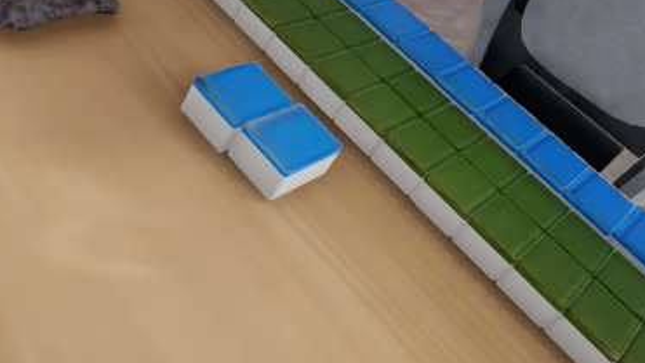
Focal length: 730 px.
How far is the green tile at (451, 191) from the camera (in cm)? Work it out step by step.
Real span ≈ 2.8 cm
Opposite edges: (431, 171), (472, 213)
Apparent span = sqrt((472 - 431)^2 + (213 - 171)^2) = 59 px
Depth = focal length * real span / apparent span = 730 * 2.8 / 59 = 34.6 cm
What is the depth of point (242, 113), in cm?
33.1
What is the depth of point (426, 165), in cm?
36.4
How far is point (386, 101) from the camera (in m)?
0.39
